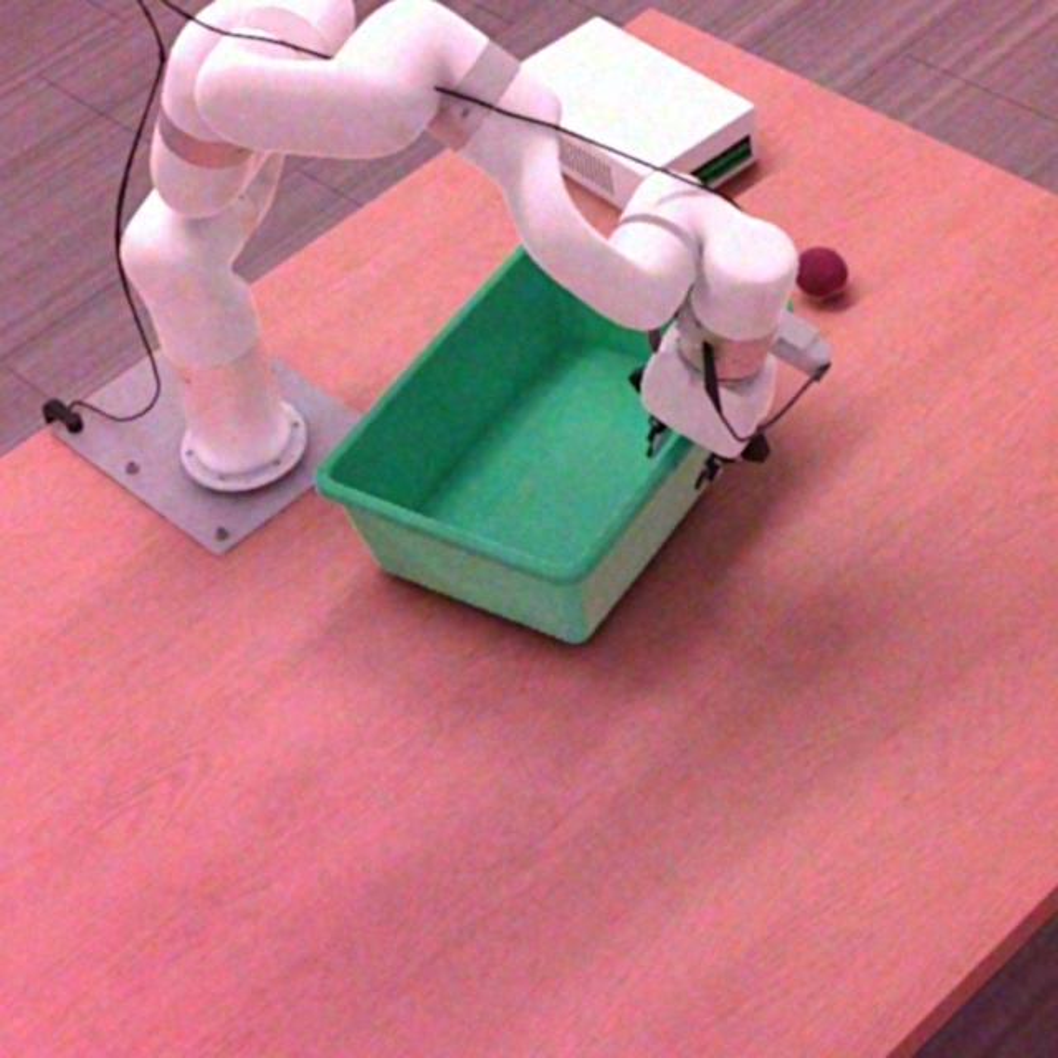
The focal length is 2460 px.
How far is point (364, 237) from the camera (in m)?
2.70
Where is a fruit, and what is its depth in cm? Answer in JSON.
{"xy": [830, 270], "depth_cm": 249.1}
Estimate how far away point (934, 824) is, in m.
2.05
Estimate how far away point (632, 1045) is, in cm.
194.5
